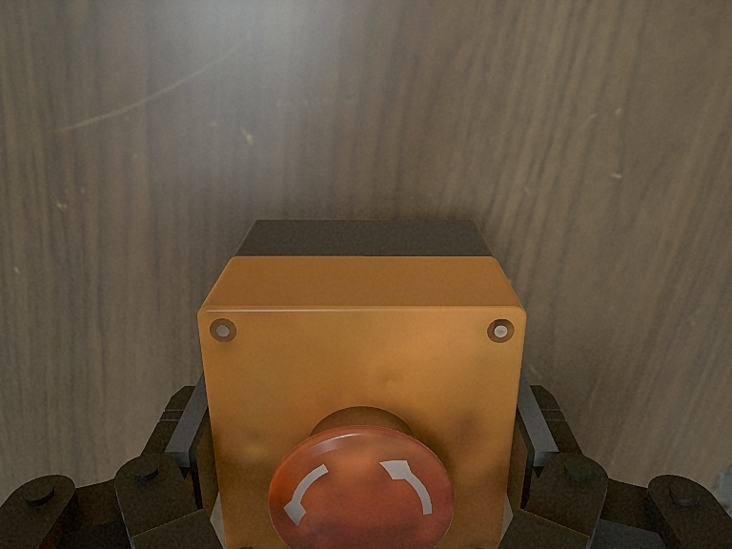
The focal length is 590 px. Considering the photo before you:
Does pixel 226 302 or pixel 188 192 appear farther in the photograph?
pixel 188 192

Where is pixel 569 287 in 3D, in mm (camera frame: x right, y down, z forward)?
(78, 5, 224)

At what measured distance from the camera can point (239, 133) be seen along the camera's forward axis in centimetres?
20.2

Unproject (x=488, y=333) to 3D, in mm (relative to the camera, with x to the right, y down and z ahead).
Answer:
(26, 13, 126)

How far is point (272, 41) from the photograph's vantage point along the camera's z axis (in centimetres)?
19.0

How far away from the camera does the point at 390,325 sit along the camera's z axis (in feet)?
0.41

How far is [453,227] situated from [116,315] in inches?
5.48

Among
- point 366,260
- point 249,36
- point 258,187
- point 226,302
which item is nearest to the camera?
point 226,302

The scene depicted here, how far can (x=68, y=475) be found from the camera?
0.26 meters

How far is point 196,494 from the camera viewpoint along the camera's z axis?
0.13 metres

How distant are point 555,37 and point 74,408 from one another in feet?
0.77

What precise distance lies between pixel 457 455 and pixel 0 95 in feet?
0.61

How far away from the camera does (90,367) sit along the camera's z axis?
0.788 ft

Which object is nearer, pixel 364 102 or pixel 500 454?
pixel 500 454

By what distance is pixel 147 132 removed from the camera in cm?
20.2

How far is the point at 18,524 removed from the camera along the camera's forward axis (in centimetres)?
10.5

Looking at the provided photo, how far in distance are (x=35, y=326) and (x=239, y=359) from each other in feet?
0.48
